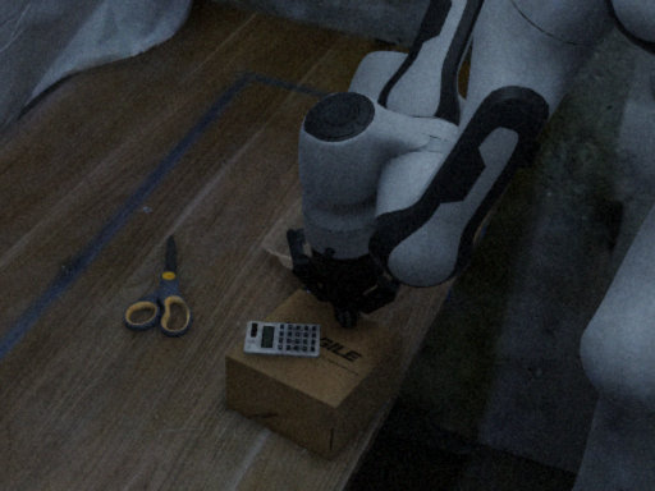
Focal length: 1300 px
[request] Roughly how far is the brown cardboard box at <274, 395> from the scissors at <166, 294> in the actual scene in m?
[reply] Approximately 0.28m.
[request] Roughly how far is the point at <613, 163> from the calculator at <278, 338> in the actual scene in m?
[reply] Approximately 0.98m.
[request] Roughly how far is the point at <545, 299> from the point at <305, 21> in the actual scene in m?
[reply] Approximately 0.70m.
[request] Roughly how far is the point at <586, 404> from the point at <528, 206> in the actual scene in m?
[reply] Approximately 0.46m.
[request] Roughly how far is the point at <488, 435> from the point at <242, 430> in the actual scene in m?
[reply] Approximately 1.30m.
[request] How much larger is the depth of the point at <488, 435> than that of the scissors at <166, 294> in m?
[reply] Approximately 1.04m.
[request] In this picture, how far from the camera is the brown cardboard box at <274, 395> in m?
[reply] Approximately 1.48m.
